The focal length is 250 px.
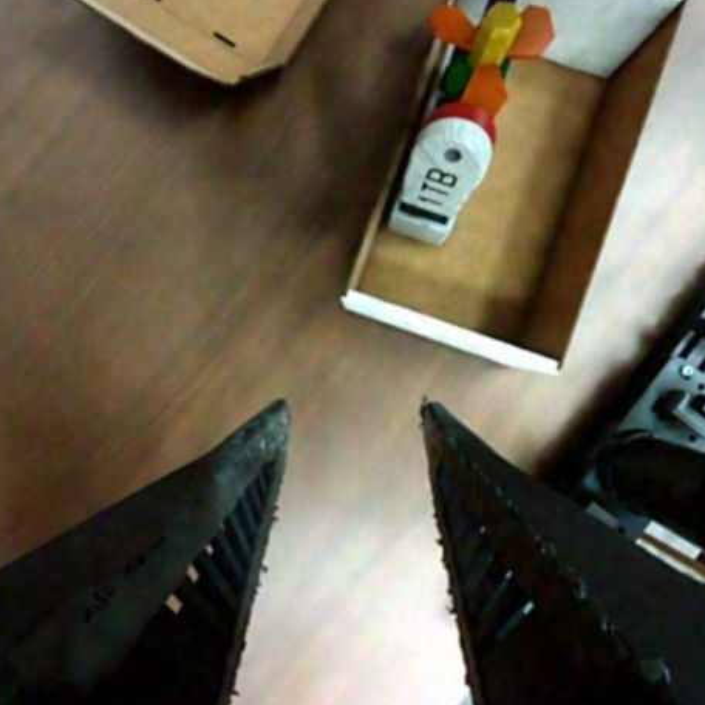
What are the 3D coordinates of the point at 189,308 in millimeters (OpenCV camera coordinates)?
(-159, -47, 249)

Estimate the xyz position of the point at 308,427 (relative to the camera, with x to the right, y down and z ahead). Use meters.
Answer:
(-0.041, 0.071, 0.250)

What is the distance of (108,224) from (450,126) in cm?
31.9

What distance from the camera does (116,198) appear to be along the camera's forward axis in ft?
0.806

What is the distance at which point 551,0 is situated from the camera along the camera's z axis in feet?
0.600

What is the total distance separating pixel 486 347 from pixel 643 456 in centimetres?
14.7

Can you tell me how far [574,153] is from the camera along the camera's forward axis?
0.222 metres

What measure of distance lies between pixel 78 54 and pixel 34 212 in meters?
0.165

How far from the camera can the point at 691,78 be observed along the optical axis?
0.216m

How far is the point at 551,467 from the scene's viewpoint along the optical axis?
0.243 metres

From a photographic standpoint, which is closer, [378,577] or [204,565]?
[204,565]

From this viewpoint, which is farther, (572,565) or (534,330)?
(534,330)

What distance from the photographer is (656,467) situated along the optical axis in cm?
17.6

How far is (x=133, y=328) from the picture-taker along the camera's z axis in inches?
9.93

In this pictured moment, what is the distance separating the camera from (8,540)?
269 mm

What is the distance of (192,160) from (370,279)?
214 millimetres

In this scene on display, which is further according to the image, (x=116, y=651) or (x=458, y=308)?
(x=458, y=308)
